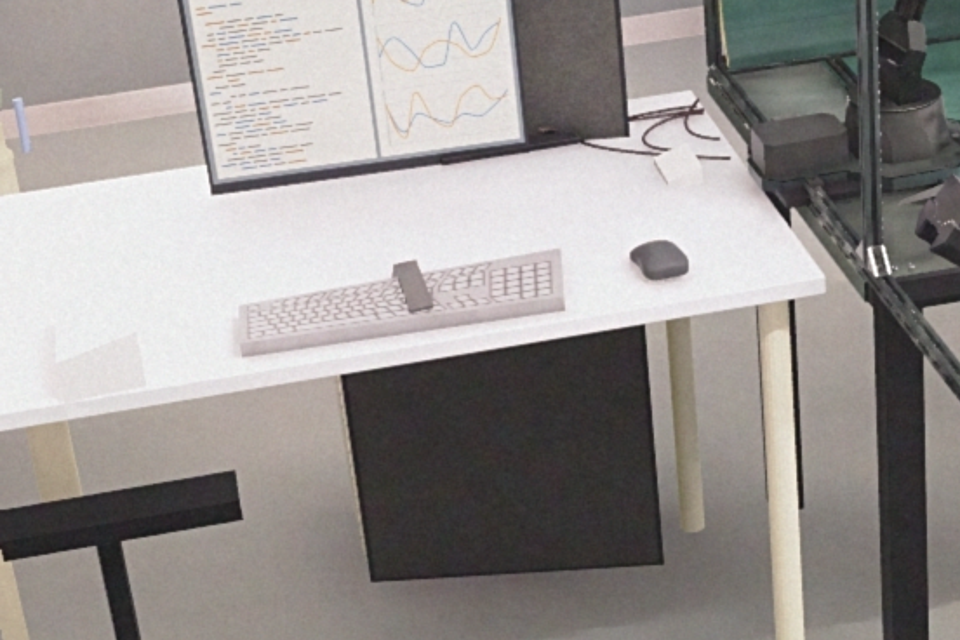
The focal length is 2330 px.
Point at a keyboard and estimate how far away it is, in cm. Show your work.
Pixel: (284, 317)
Endpoints: (240, 333), (563, 279)
Apparent span = √((563 − 240)² + (333 − 279)²) = 327 px
Real span ≈ 39.9 cm
Distance = focal length × real span ÷ apparent span = 2330 × 39.9 ÷ 327 = 284.3 cm
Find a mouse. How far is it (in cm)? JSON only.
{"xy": [668, 265], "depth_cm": 286.9}
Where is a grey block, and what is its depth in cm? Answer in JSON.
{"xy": [406, 272], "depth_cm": 291.9}
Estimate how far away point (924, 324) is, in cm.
264.3
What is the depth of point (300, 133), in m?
3.231
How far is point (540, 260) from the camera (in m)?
2.923
